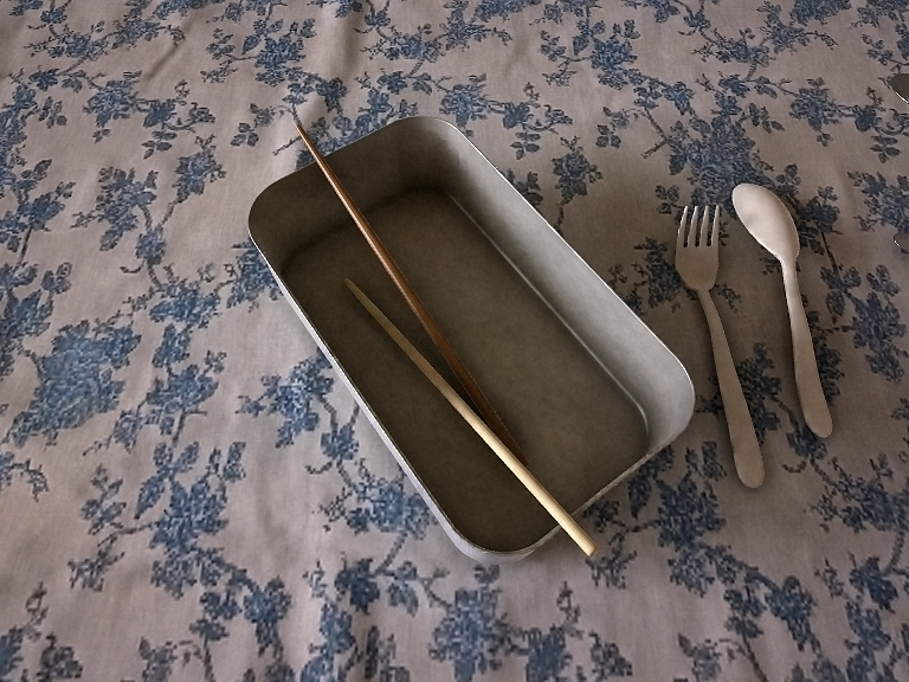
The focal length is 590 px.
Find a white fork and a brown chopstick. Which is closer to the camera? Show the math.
White fork: pixel (698, 264), depth ≈ 34.5 cm
Brown chopstick: pixel (479, 401), depth ≈ 29.1 cm
Comparison: 29.1 < 34.5
Closer: brown chopstick
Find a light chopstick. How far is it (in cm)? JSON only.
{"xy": [588, 542], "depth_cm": 21.7}
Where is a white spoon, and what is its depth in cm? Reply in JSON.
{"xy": [756, 212], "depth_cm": 34.6}
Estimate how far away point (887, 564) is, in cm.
27.9
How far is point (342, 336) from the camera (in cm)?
32.5
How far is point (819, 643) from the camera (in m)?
0.26
